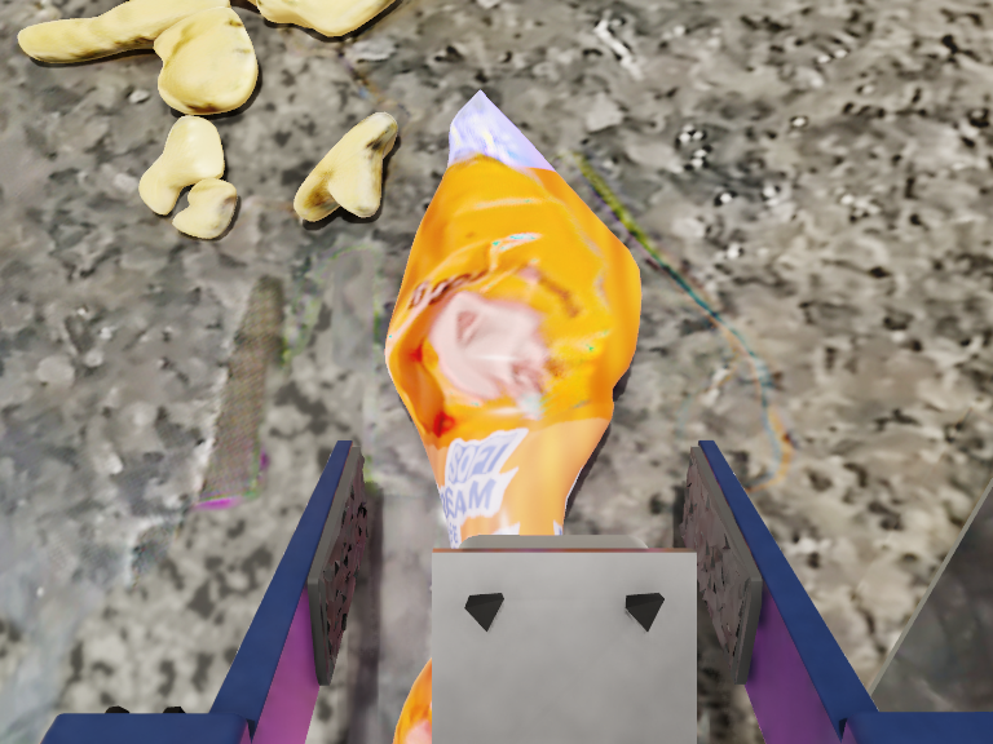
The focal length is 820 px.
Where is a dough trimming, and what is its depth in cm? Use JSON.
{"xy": [193, 79], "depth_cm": 24.9}
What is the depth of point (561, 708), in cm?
8.3
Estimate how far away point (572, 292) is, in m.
0.213
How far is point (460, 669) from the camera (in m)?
0.083
